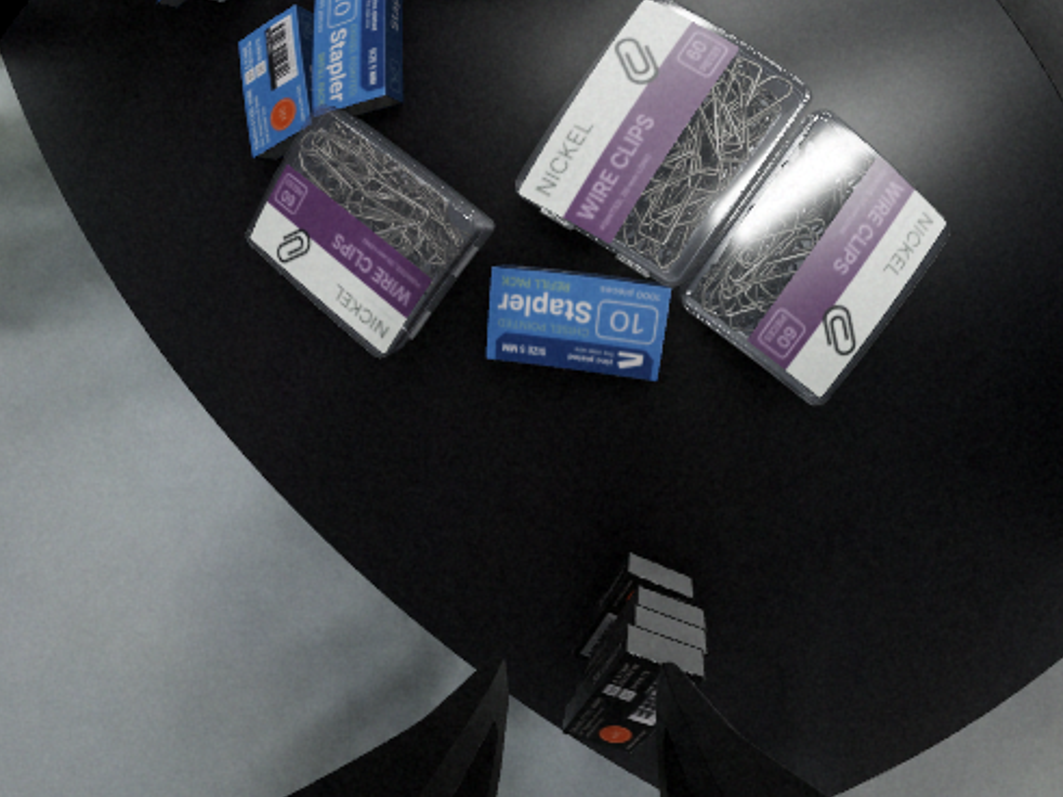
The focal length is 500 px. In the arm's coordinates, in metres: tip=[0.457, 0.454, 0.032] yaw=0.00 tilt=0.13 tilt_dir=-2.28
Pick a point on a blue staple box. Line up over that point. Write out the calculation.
Blue staple box: pixel (533, 321)
Where the gripper would land: (608, 505)
Offset right in the image: about -0.022 m
Offset up in the image: about 0.065 m
Image right, in the arm's axes = (cos(yaw), sin(yaw)) = (cos(0.00), sin(0.00)) = (1.000, 0.000)
Image up, in the arm's axes = (-sin(yaw), cos(yaw)) = (0.000, 1.000)
Move = offset right * image right + offset up * image up = -0.022 * (1.000, 0.000) + 0.065 * (0.000, 1.000) = (-0.022, 0.065) m
New position = tip + move = (0.457, 0.454) + (-0.022, 0.065) = (0.435, 0.519) m
Distance to move = sqrt((-0.022)^2 + 0.065^2) = 0.069 m
Lined up already (within 0.02 m)? 0.069 >= 0.02, so no
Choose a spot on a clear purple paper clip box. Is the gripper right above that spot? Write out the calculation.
Clear purple paper clip box: pixel (810, 204)
Where the gripper would land: (608, 505)
Offset right in the image: about 0.049 m
Offset up in the image: about 0.102 m
Image right, in the arm's axes = (cos(yaw), sin(yaw)) = (cos(0.00), sin(0.00)) = (1.000, 0.000)
Image up, in the arm's axes = (-sin(yaw), cos(yaw)) = (0.000, 1.000)
Move = offset right * image right + offset up * image up = 0.049 * (1.000, 0.000) + 0.102 * (0.000, 1.000) = (0.049, 0.102) m
New position = tip + move = (0.457, 0.454) + (0.049, 0.102) = (0.506, 0.556) m
Distance to move = sqrt(0.049^2 + 0.102^2) = 0.113 m
Lined up (within 0.02 m)? 0.113 >= 0.02, so no
